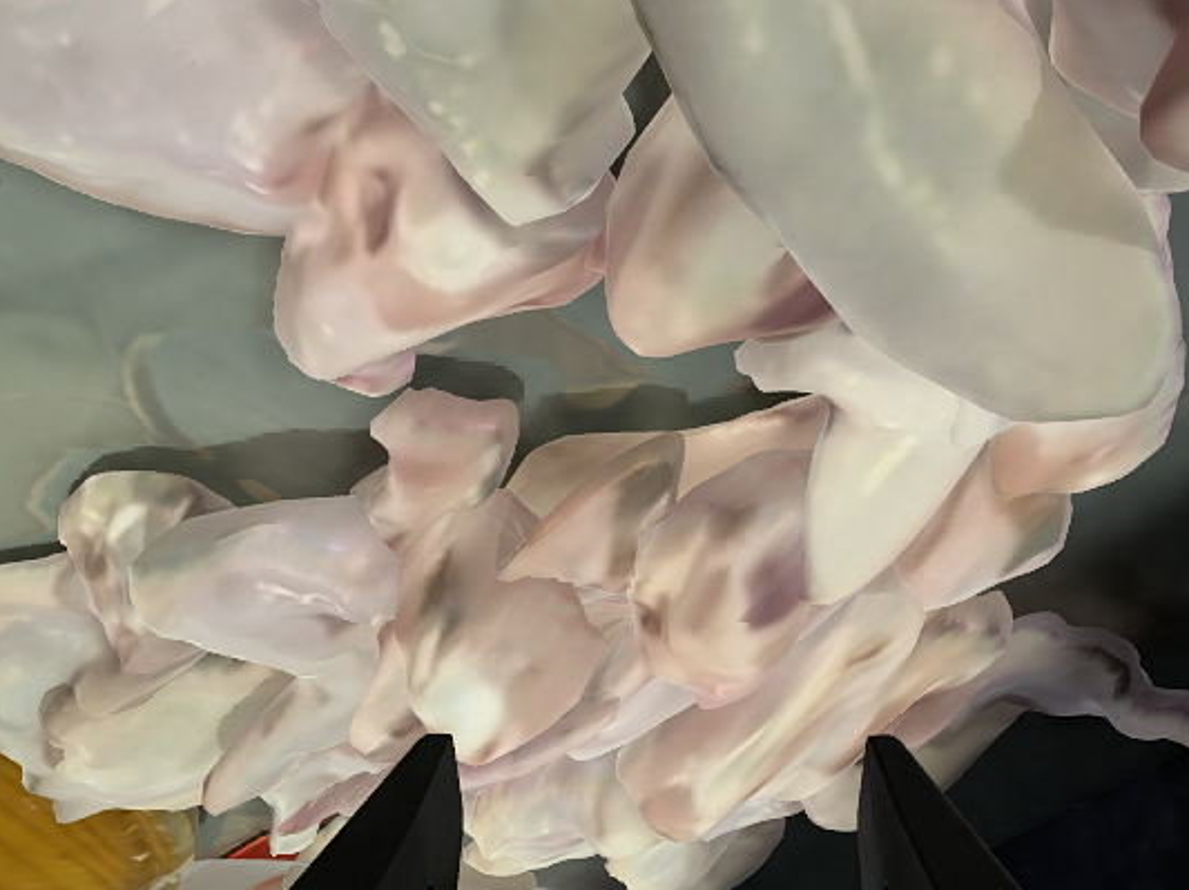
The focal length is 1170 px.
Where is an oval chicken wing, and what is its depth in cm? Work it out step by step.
Position in the image: (906, 141)
Endpoints: (795, 260), (1066, 91)
Size in the image = √((1066 − 795)² + (260 − 91)²) = 319 px
Physical size ≈ 3.5 cm
Distance from the camera = focal length × physical size / size in the image = 1170 × 3.5 / 319 = 12.8 cm
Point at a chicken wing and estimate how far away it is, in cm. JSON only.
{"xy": [244, 581], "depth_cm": 25.5}
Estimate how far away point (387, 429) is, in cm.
24.4
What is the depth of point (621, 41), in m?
0.163
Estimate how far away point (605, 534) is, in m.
0.262
